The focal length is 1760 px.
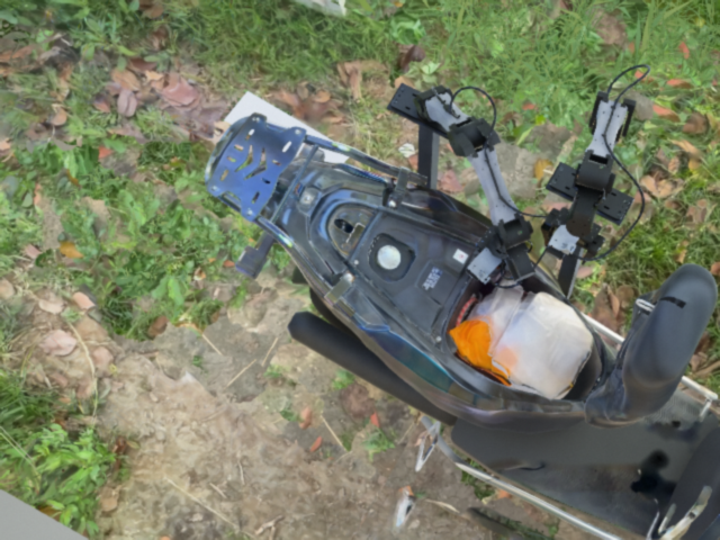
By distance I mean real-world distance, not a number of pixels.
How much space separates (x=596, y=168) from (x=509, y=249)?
38.9cm

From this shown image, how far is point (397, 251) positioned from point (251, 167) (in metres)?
0.43

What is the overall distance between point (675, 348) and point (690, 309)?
88 mm

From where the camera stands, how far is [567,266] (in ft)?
16.14

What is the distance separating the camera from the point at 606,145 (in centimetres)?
392.0

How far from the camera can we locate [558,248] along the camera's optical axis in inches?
156.15

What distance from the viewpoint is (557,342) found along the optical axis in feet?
14.42

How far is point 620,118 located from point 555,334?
65.4 cm

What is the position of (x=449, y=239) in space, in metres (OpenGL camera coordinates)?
(0.226, 0.078, -4.457)

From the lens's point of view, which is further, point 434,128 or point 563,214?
point 434,128

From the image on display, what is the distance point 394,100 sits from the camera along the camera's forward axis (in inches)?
178.30

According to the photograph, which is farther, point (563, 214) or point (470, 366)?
point (470, 366)

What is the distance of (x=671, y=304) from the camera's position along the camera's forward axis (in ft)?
12.31

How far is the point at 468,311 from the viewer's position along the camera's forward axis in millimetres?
4517

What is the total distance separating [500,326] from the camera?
14.505ft

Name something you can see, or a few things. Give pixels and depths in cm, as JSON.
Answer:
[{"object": "bent metal tubing", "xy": [678, 530], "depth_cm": 422.4}, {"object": "black scooter seat", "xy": [647, 363], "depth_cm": 379.4}, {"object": "orange bag", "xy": [465, 335], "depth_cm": 445.2}, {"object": "white bag", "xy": [531, 358], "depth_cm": 438.1}, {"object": "black plastic panel", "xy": [428, 299], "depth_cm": 441.0}]

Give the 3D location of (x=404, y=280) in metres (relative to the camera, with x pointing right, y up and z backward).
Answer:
(0.111, -0.027, -4.414)
